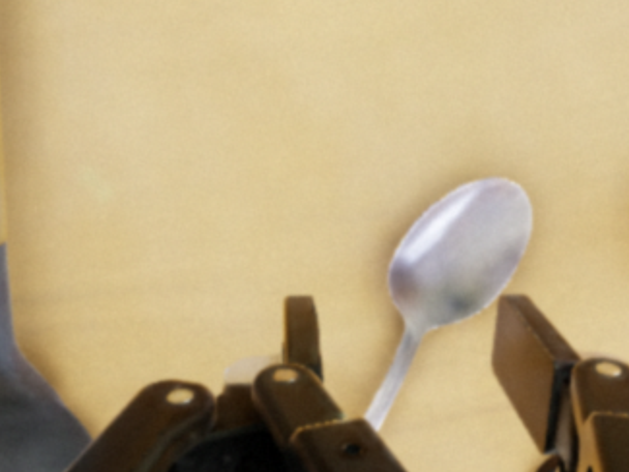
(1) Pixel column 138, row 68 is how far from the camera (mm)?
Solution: 216
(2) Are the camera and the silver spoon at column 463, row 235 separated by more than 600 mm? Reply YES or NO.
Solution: NO
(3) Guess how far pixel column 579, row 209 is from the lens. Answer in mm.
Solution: 239
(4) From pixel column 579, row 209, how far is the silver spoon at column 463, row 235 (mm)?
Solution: 44
